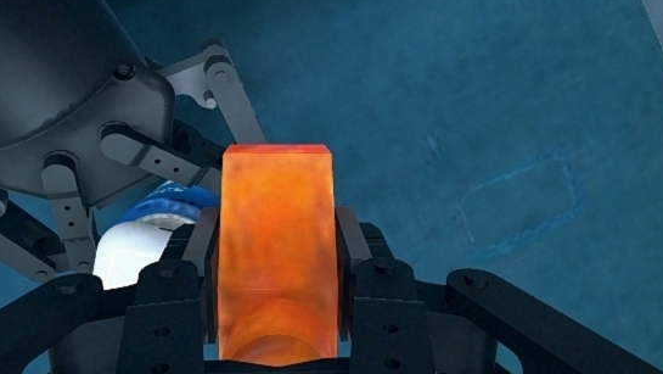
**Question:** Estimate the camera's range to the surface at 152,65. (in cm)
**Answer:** Depth: 21.8 centimeters.

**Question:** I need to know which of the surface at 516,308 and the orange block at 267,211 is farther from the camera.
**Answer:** The orange block at 267,211, it's more distant.

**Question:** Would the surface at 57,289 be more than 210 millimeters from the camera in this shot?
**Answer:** nope

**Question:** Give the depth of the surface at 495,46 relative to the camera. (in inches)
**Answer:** That's 13.4 inches.

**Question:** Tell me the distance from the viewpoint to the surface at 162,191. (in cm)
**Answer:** That's 25.4 centimeters.

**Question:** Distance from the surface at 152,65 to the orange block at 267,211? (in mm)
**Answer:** Straight line: 113 millimeters.

